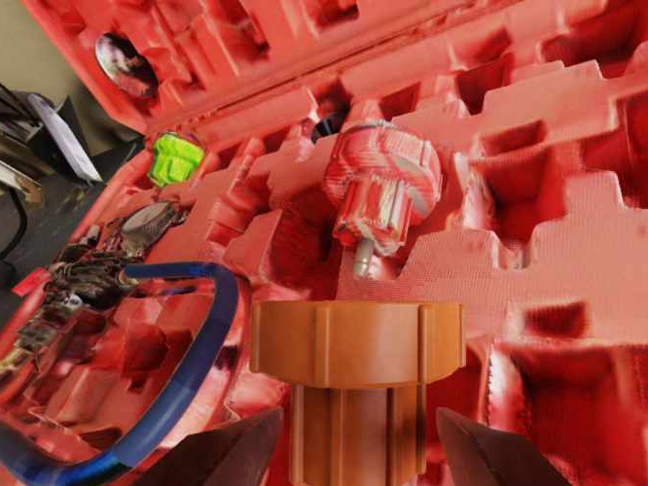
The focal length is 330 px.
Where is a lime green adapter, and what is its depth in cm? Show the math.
Location: (180, 154)
Edge pixels: (154, 184), (186, 136)
Size in the image = √((186 - 154)² + (184 - 136)²) = 58 px
Actual size ≈ 6.4 cm
Distance = focal length · actual size / size in the image = 330 · 6.4 / 58 = 36.4 cm
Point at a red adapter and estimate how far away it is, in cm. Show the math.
Location: (372, 184)
Edge pixels: (351, 127), (405, 238)
Size in the image = √((405 - 351)² + (238 - 127)²) = 123 px
Actual size ≈ 6.4 cm
Distance = focal length · actual size / size in the image = 330 · 6.4 / 123 = 17.2 cm
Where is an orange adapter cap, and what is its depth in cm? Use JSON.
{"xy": [365, 422], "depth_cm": 8.2}
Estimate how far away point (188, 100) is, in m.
0.371
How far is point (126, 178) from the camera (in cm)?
41.8
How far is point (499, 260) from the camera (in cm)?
15.3
